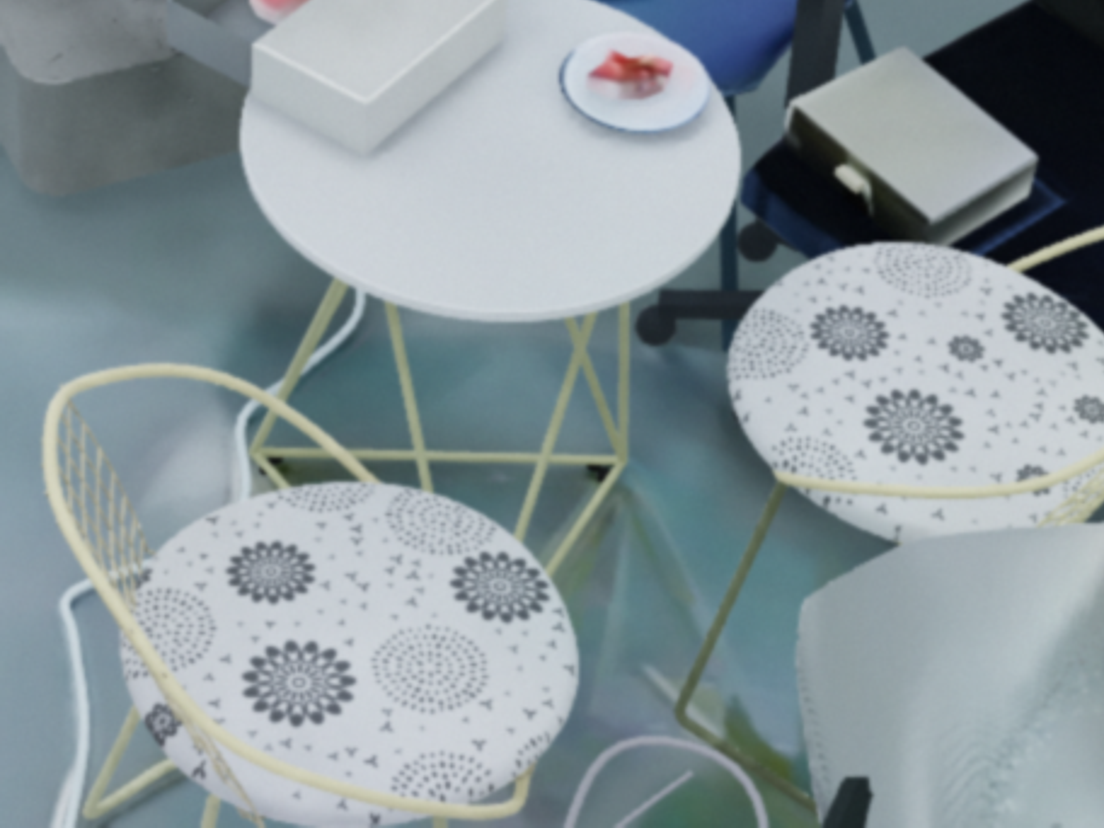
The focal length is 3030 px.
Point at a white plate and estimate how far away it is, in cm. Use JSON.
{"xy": [686, 98], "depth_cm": 317.8}
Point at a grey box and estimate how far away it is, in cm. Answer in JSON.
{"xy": [901, 180], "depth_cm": 338.9}
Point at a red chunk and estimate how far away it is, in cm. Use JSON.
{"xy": [608, 76], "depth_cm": 315.7}
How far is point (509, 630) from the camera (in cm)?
286.9
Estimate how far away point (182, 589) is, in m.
2.865
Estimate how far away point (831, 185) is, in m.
3.468
